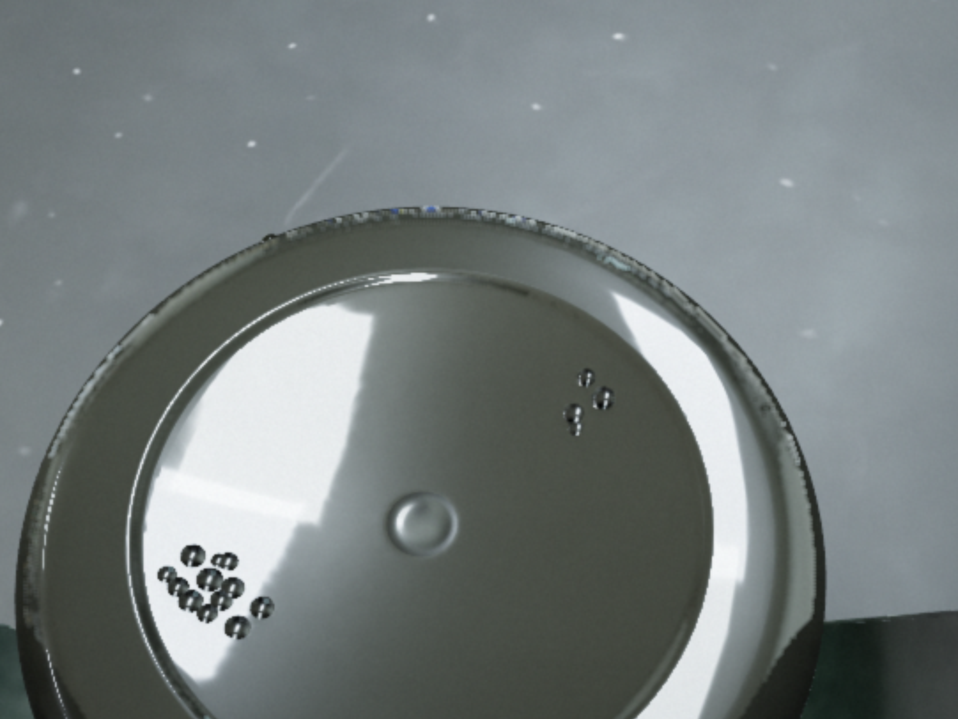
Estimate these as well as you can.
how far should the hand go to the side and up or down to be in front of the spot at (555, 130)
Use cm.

2.4 cm to the right / 0.4 cm up

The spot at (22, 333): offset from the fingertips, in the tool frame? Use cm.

8.6 cm to the left / 2.4 cm down / 12.2 cm forward

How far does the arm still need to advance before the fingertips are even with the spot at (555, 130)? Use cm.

about 17.0 cm

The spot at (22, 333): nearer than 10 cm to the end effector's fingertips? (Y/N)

N

